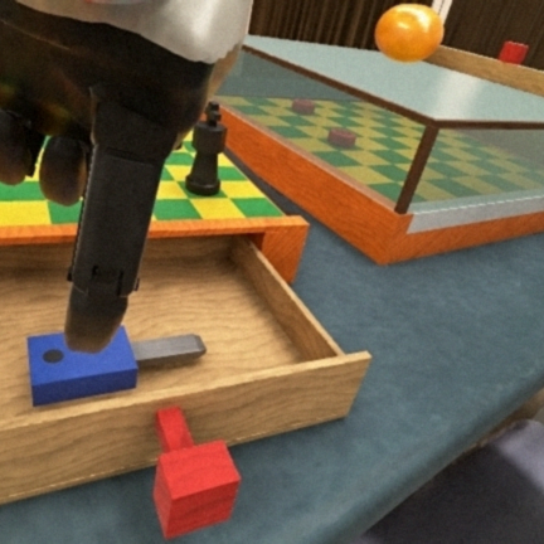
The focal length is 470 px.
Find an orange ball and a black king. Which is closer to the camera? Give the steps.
Orange ball: pixel (407, 32), depth ~ 52.0 cm
Black king: pixel (207, 166), depth ~ 27.8 cm
Compare the depths: 27.8 < 52.0
Closer: black king
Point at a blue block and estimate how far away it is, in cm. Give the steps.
Location: (47, 378)
Endpoints: (30, 371), (206, 349)
Size in the image = sqrt((206 - 30)**2 + (371 - 349)**2) = 177 px
Actual size ~ 7.3 cm
Depth = focal length * actual size / size in the image = 470 * 7.3 / 177 = 19.4 cm
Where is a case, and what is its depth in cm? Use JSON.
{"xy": [440, 129], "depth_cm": 29.0}
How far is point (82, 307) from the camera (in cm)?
12.9
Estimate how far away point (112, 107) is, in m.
0.11
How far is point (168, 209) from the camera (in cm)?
26.1
